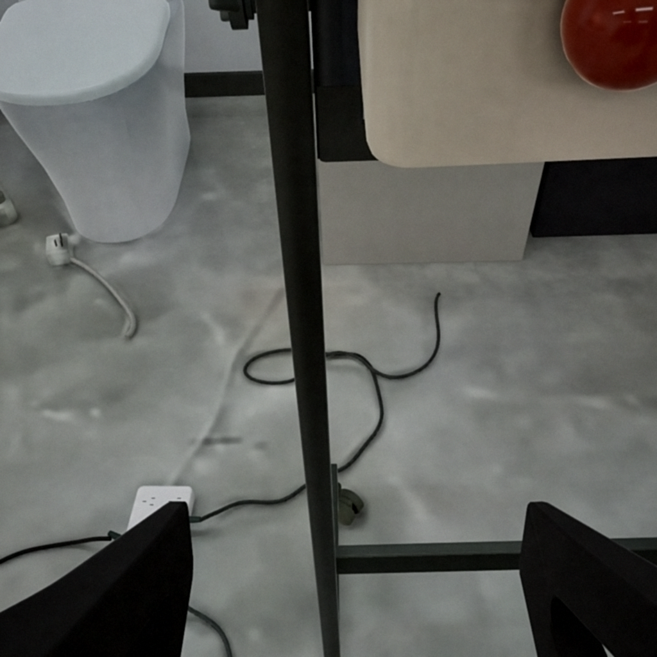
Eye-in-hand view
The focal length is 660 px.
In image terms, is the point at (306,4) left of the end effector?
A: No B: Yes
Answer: B: Yes
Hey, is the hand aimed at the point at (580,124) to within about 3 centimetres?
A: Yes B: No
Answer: B: No
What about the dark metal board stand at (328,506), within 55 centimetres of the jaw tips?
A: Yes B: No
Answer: A: Yes
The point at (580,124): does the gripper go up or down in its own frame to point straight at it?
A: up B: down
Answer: A: up
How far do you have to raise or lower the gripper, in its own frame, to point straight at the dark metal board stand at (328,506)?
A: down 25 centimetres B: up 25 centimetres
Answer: A: down 25 centimetres
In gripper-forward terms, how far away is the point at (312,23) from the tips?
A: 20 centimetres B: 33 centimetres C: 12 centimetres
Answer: A: 20 centimetres
